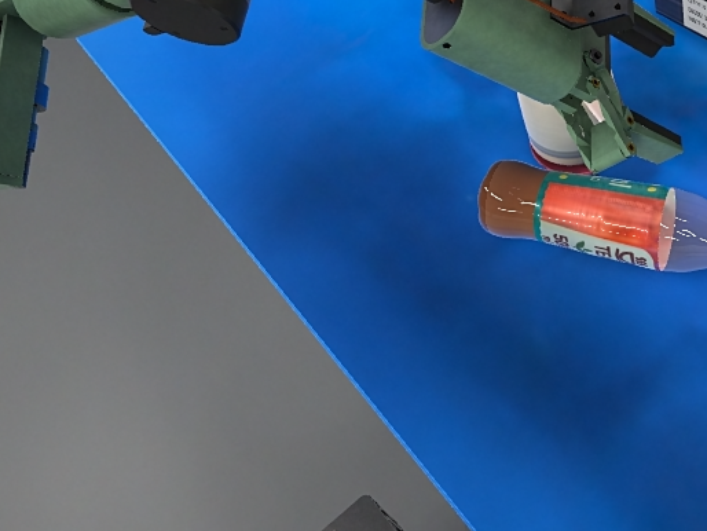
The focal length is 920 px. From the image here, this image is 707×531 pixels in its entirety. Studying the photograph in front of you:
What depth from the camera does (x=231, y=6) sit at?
1.436 ft

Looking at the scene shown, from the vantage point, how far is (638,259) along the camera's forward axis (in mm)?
684

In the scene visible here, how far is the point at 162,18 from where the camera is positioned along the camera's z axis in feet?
1.494

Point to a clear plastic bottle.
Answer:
[619, 204]

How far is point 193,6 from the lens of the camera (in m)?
0.430

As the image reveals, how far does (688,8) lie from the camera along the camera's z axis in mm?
796

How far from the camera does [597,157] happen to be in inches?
22.35

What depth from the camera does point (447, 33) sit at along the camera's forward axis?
1.662ft
